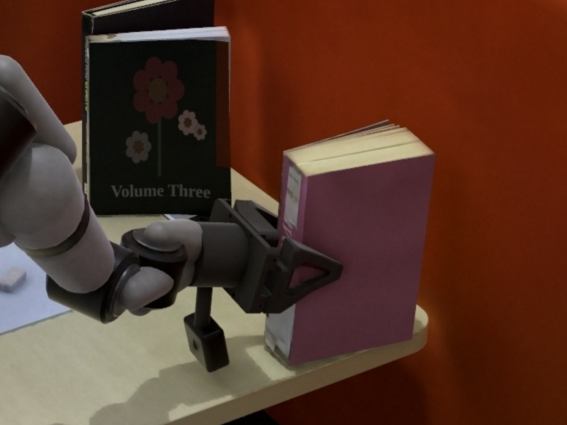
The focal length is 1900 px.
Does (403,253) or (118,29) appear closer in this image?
(403,253)

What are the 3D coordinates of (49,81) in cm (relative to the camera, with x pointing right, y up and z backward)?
(-29.9, 16.7, -242.2)

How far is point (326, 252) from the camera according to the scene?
1693 millimetres

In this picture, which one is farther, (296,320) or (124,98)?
(124,98)

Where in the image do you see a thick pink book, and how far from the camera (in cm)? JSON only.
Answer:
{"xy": [340, 206], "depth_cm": 167.6}

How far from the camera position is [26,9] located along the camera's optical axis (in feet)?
7.953

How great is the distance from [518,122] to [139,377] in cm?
41.0

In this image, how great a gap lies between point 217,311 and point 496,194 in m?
0.297

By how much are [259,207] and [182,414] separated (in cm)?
19.7

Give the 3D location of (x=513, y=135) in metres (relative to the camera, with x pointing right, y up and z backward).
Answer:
(0.202, 0.068, -1.672)

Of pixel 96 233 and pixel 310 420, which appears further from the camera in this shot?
pixel 310 420

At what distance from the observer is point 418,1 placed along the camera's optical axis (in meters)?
1.736

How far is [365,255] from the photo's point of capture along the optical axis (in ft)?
5.625

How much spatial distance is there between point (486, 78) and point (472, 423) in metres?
0.357

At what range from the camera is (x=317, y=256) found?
167.1 cm

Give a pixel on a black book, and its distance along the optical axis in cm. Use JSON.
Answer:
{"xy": [146, 116], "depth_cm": 192.0}

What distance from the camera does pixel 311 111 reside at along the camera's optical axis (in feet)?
6.337

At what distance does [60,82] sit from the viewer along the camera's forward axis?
2396mm

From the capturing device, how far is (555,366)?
1.704 meters
